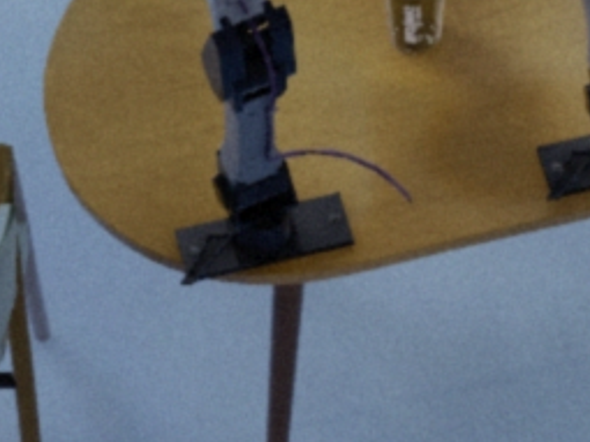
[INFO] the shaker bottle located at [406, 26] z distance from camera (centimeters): 423
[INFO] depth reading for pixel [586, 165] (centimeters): 414
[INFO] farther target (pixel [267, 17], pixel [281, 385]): pixel [281, 385]
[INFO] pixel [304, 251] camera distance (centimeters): 412
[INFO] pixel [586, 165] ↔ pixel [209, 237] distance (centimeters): 47
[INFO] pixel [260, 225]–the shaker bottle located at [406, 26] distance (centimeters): 34
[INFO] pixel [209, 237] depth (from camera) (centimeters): 412
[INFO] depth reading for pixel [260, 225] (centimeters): 408
